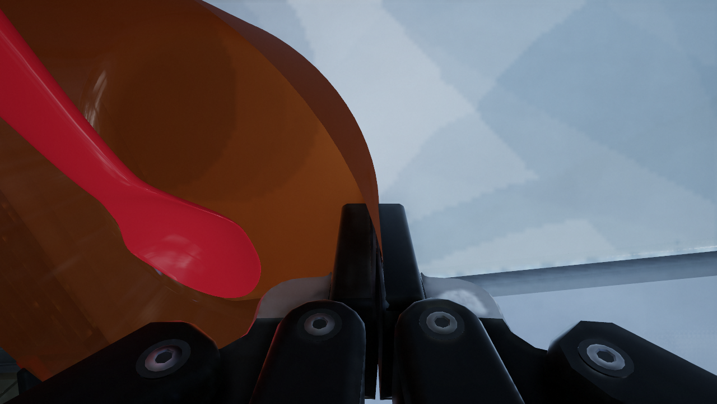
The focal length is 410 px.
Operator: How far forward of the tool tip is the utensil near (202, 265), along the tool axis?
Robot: ~2.9 centimeters.
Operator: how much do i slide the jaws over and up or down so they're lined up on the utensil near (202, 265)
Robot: 5.5 centimeters to the left and 2.7 centimeters down.
